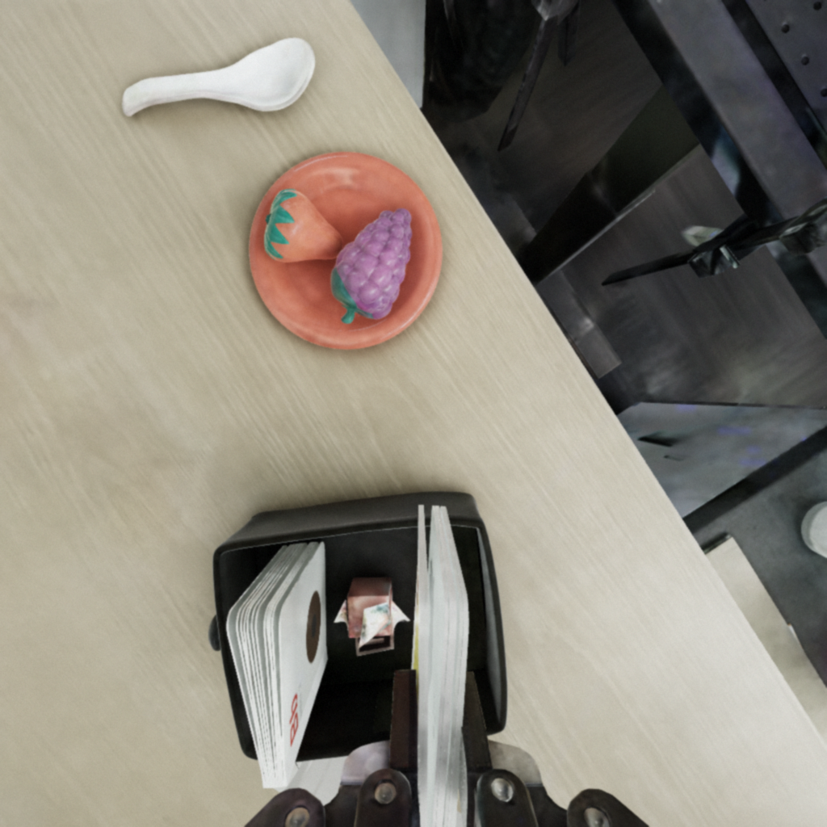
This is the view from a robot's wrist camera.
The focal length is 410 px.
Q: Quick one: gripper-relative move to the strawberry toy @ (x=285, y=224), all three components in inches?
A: left by 3.3, then up by 7.9, then forward by 5.1
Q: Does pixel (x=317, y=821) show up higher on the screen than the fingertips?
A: no
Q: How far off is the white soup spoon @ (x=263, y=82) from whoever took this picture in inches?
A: 11.3
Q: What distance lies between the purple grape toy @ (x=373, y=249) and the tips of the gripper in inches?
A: 9.1
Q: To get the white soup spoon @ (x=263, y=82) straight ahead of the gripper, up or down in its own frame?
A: up
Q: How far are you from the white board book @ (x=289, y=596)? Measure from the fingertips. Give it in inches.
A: 4.2
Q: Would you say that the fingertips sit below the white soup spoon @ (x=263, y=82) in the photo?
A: yes
